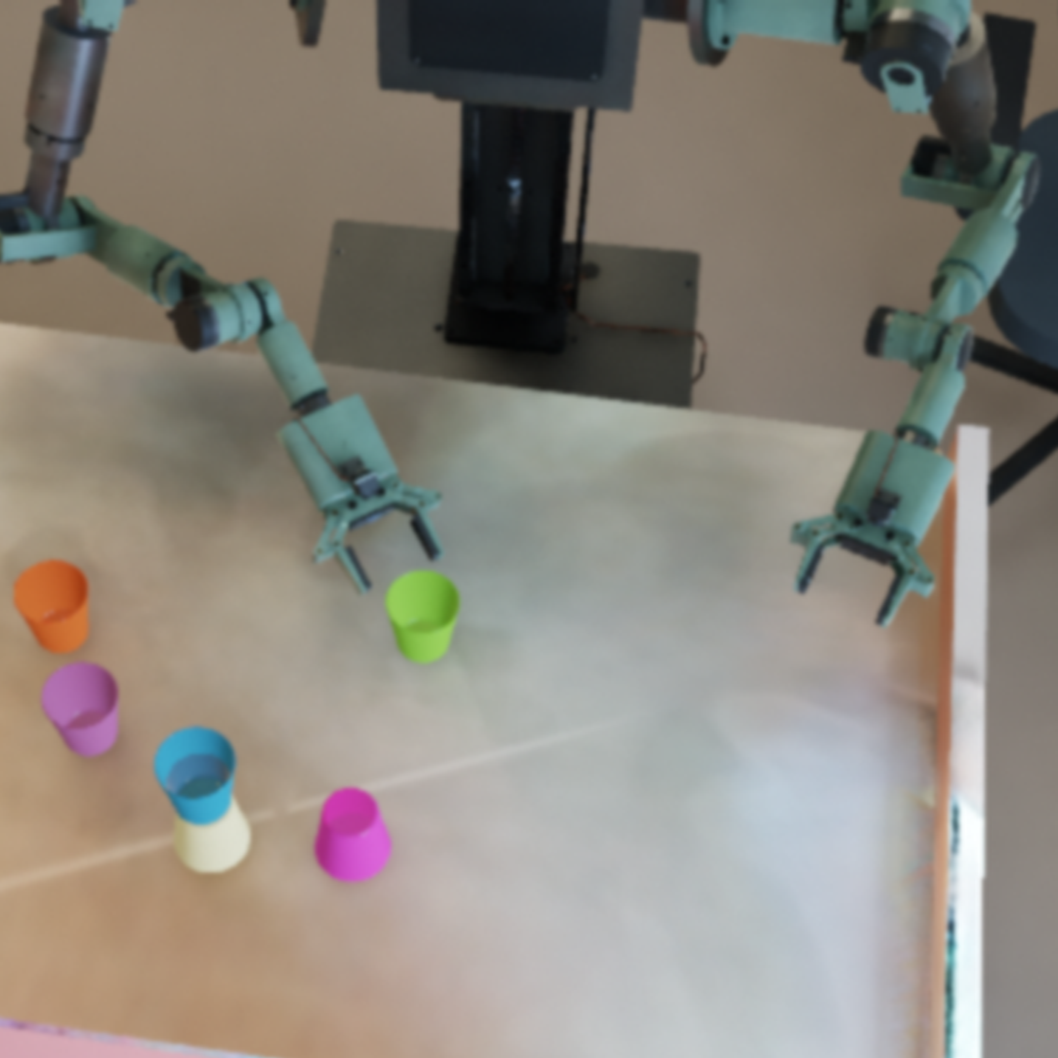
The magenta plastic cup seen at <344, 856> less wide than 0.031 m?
no
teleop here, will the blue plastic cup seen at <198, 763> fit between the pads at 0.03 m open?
no
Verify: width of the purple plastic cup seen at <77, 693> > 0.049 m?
yes
